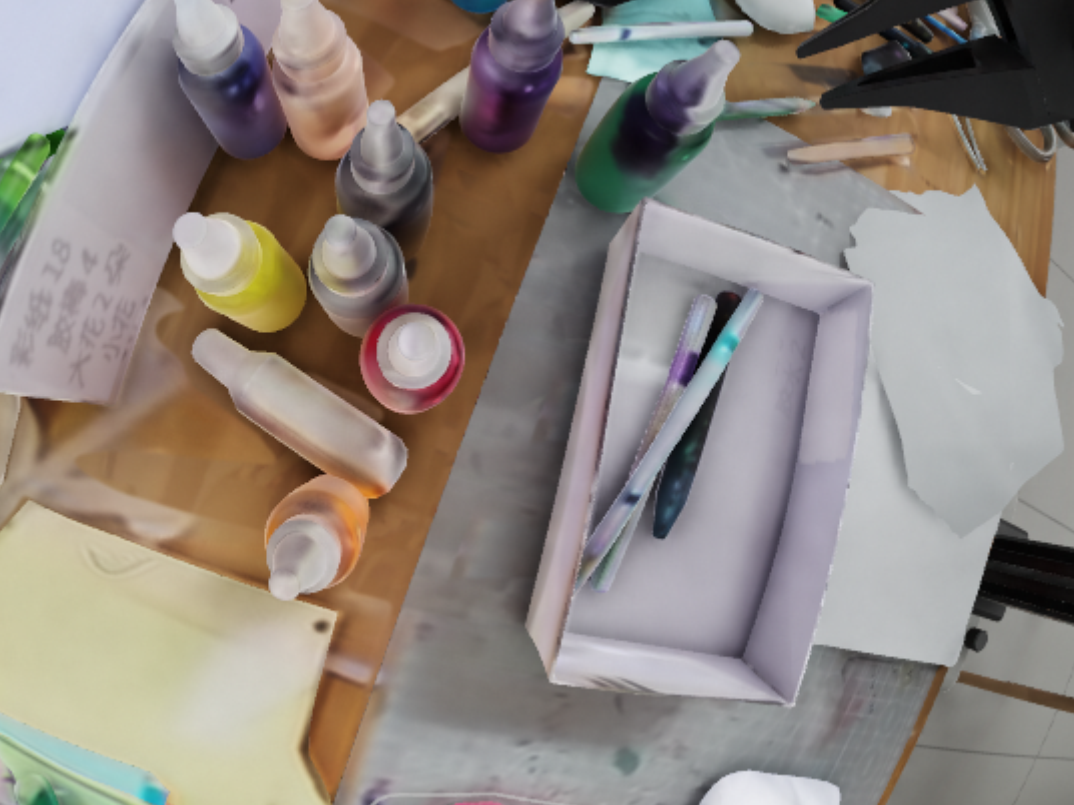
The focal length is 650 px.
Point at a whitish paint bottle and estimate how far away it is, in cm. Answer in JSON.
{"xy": [363, 439], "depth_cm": 23.3}
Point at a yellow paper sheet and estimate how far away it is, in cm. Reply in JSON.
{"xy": [251, 659], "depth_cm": 23.8}
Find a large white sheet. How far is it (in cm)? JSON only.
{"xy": [952, 459], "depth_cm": 29.6}
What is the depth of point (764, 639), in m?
0.263
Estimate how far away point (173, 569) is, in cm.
23.2
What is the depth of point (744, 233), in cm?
22.0
